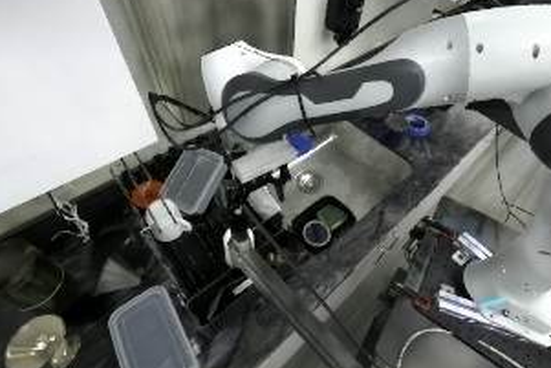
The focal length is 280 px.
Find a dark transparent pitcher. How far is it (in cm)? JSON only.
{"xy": [15, 268], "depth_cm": 55.6}
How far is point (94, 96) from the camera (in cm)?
34.8
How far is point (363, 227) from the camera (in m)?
0.860
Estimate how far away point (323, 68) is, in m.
1.213
